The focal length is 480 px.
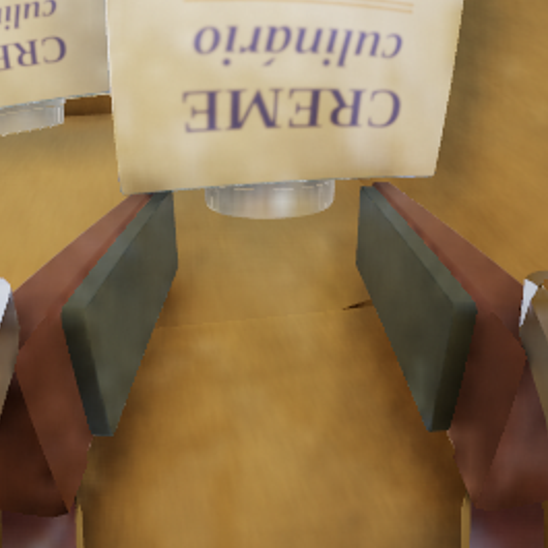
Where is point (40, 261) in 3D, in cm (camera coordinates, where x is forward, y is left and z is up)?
(11.4, 6.0, 0.3)

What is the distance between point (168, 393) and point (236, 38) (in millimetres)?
66

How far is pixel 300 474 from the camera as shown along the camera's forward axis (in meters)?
0.070

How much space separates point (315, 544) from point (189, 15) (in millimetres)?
89

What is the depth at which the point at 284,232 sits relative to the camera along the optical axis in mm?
137

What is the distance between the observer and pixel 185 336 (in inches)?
3.82

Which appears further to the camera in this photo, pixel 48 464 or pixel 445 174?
pixel 445 174

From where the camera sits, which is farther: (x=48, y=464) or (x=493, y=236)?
(x=493, y=236)

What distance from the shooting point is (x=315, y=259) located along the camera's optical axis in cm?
12.6

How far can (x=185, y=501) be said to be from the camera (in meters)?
0.065

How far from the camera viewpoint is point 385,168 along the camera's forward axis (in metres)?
0.108

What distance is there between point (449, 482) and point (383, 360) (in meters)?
0.031

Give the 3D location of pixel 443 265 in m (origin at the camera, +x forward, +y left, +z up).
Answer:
(0.063, -0.023, 0.001)

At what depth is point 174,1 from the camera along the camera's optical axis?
0.248 feet

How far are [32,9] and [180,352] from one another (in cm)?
11.8

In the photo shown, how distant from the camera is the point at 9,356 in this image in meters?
0.037

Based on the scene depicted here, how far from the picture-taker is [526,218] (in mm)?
100

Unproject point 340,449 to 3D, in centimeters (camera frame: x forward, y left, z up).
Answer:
(7.5, -1.1, -2.9)

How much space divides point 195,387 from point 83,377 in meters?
0.032

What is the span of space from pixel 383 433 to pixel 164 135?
0.069 m
